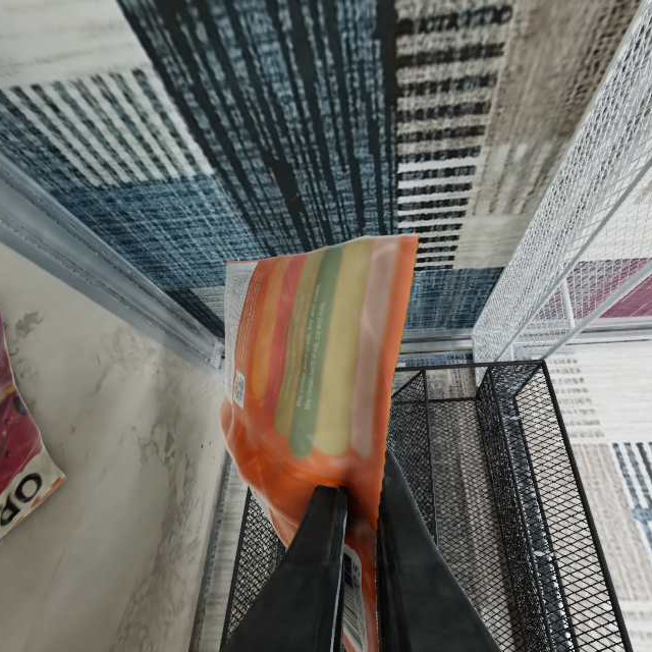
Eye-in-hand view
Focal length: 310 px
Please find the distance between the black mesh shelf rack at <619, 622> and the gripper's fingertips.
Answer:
253 mm away.
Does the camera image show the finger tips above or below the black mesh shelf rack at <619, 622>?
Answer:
The finger tips appear above the black mesh shelf rack at <619, 622> in the camera image.
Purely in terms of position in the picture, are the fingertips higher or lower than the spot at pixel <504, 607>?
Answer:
The fingertips are higher in the picture.
